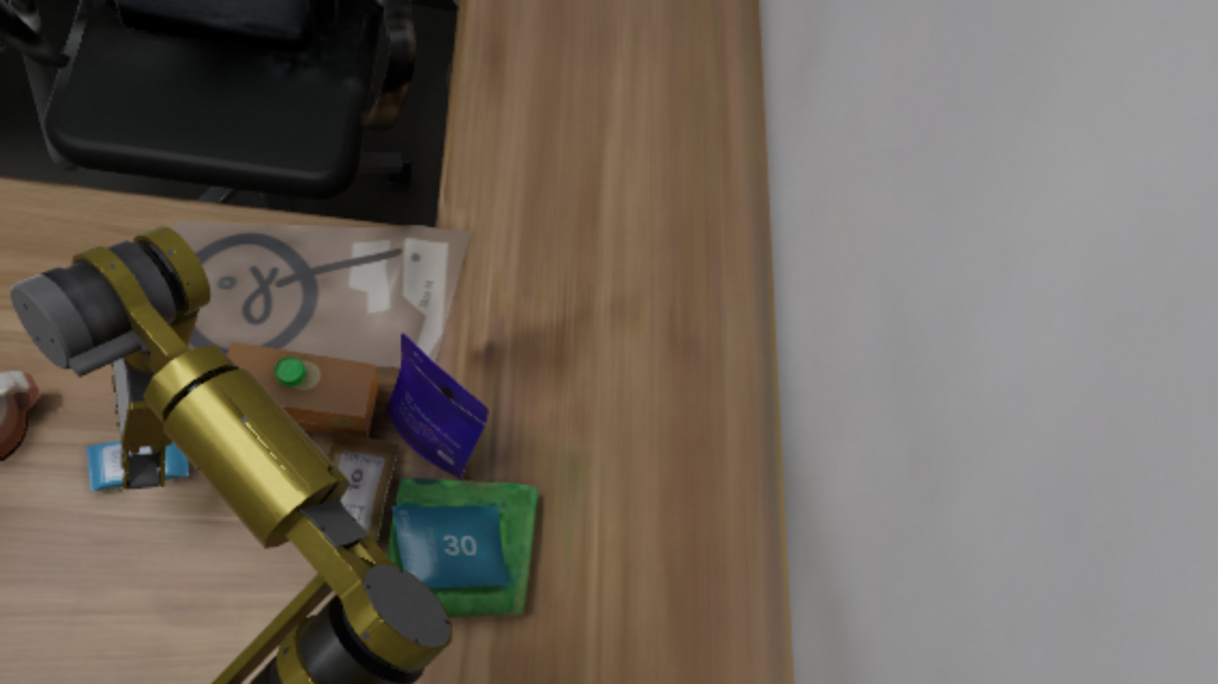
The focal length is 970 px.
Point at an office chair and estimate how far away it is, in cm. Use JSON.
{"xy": [264, 119], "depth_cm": 155.7}
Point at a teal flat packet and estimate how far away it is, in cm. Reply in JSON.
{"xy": [447, 537], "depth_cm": 103.9}
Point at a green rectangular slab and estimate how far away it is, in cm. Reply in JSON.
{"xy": [477, 597], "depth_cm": 103.1}
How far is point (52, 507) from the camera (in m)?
0.983
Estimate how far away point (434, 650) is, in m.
0.619
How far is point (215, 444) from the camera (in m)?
0.618
